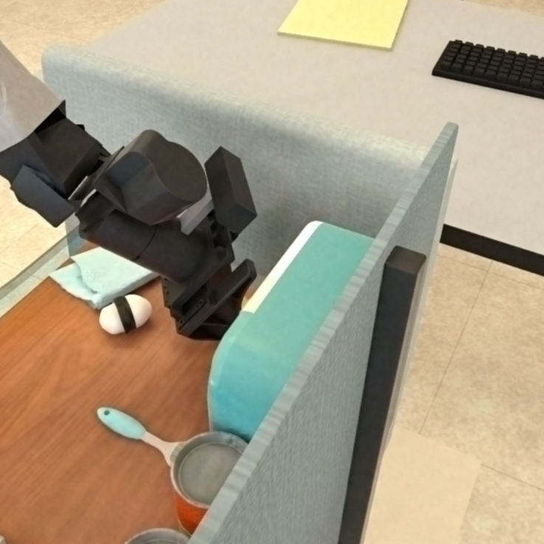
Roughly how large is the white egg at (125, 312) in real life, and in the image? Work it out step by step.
Real size ~ 5.0 cm
Edges: (107, 331), (141, 297)
Size in pixels = sqrt((141 - 107)**2 + (331 - 297)**2) = 48 px
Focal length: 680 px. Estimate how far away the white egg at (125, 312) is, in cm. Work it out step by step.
Depth = focal length * real size / size in pixels = 680 * 5.0 / 48 = 70.8 cm
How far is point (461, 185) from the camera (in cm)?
91.0
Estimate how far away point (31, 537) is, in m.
0.56
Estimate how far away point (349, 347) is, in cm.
41.0
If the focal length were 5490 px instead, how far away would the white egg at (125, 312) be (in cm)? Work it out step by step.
Depth = focal length * real size / size in pixels = 5490 * 5.0 / 48 = 571.9 cm
